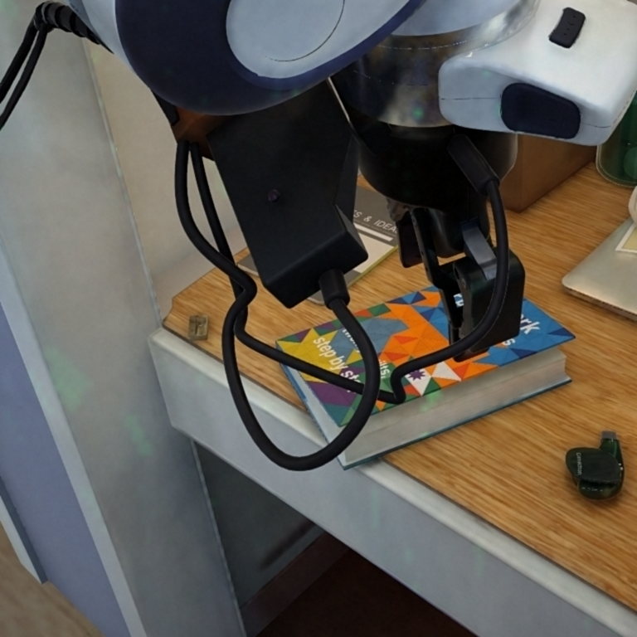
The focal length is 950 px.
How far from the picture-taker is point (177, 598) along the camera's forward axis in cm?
125.7

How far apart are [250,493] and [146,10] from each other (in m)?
1.177

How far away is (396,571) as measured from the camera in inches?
35.39

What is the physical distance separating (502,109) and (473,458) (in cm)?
51.0

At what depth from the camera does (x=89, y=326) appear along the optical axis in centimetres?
96.6

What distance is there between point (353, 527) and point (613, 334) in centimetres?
31.7

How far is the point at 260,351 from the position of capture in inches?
15.28

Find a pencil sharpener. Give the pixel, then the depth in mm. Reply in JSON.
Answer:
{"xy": [195, 333], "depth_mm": 994}

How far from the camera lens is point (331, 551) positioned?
5.322ft

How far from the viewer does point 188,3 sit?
26.7 cm

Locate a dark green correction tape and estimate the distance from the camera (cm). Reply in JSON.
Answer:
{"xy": [595, 480], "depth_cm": 76.3}

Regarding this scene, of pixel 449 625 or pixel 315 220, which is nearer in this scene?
pixel 315 220

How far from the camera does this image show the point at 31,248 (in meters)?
0.880

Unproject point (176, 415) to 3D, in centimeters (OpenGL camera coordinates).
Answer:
(-16.1, -11.0, -107.8)

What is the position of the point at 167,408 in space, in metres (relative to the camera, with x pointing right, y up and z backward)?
(-0.172, -0.103, -1.084)

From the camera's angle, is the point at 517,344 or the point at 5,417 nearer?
the point at 517,344

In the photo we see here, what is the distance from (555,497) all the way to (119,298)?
47.3 centimetres

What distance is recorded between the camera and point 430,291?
37.89 inches

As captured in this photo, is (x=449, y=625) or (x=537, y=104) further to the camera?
(x=449, y=625)
